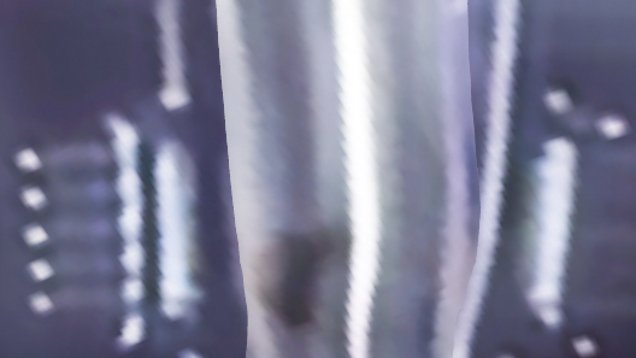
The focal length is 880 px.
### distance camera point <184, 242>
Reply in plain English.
Point <184, 242> sits about 0.067 meters away.

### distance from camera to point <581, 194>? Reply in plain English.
About 0.065 meters.

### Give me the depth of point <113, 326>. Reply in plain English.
It's about 0.069 meters away.

